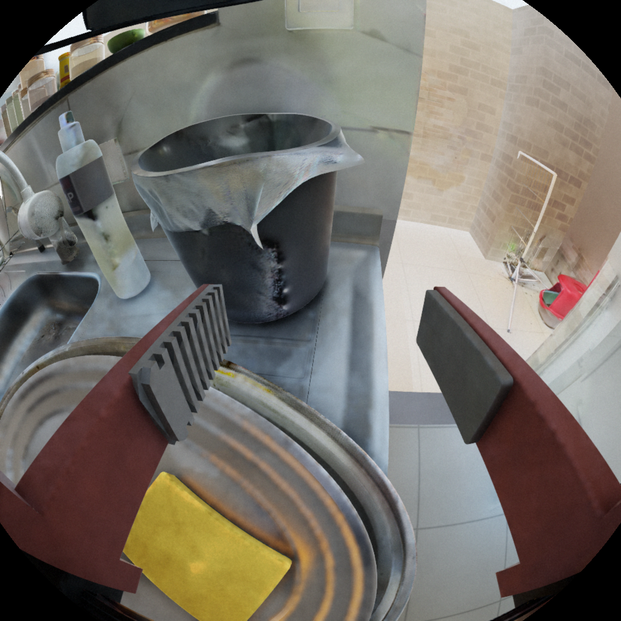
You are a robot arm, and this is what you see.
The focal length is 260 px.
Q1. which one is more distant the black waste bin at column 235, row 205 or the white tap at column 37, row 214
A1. the white tap

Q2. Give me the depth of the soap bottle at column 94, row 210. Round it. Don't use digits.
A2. twenty centimetres

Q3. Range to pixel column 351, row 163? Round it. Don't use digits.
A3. seventeen centimetres

